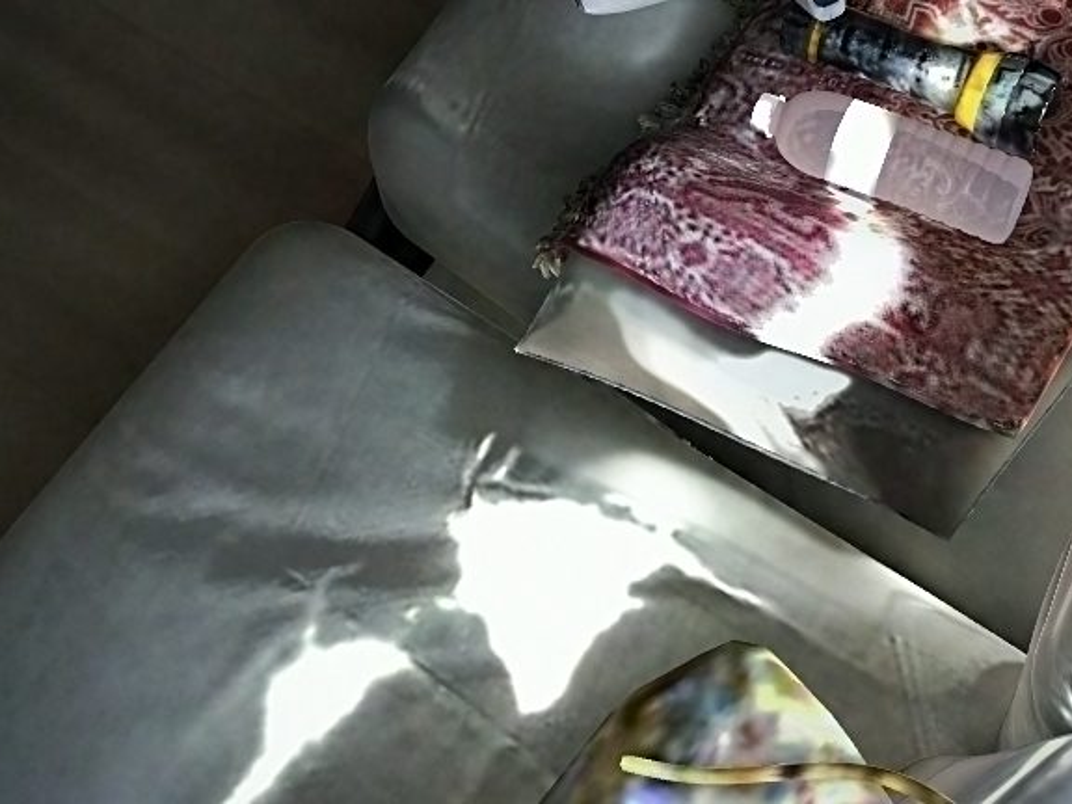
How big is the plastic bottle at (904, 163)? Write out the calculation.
True size ≈ 18.7 cm
Opposite edges: (772, 115), (1023, 206)
Size in the image = sqrt((1023 - 772)^2 + (206 - 115)^2) = 267 px
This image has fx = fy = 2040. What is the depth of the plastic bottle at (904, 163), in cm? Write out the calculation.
Distance from the camera = focal length * true size / size in the image = 2040 * 18.7 / 267 = 142.9 cm
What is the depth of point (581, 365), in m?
1.411
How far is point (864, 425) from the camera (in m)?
1.322
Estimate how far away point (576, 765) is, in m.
1.033
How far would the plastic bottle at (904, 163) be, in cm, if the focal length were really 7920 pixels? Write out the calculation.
Distance from the camera = focal length * true size / size in the image = 7920 * 18.7 / 267 = 554.7 cm
